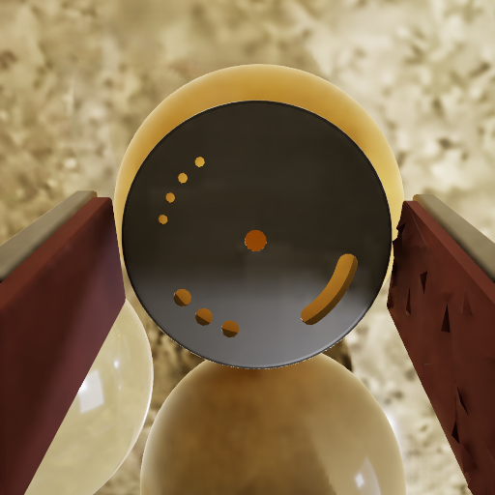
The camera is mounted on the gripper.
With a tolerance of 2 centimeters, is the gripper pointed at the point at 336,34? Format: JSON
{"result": false}
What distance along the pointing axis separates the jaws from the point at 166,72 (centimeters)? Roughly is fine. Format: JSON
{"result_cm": 10}
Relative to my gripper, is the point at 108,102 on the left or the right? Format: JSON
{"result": "left"}
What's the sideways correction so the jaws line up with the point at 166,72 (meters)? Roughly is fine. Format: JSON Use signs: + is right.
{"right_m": -0.03}
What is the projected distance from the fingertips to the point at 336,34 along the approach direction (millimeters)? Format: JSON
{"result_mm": 103}
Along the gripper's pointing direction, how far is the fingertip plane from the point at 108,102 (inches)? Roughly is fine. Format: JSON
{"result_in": 4}
